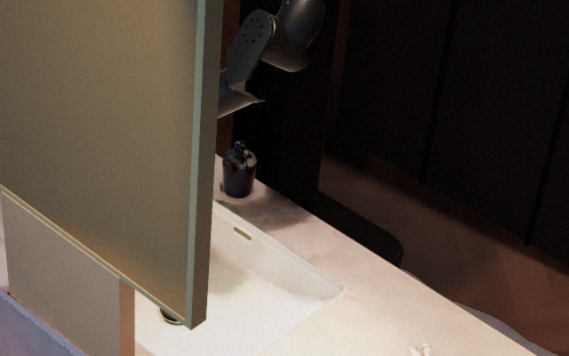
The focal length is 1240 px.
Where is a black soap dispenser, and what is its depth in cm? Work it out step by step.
Position in the image: (240, 177)
Edge pixels: (222, 169), (255, 169)
Span in the image = 255 - 222 = 33 px
Actual span ≈ 6.6 cm
Depth = focal length × actual span / span in the image = 1240 × 6.6 / 33 = 248.0 cm
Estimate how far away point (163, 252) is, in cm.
181.6
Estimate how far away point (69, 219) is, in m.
1.961
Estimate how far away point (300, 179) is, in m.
2.957
